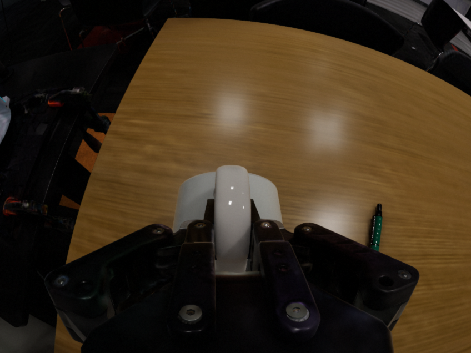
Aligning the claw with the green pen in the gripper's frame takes 17 cm to the right and 7 cm down.
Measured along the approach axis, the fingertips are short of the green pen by 7 cm.
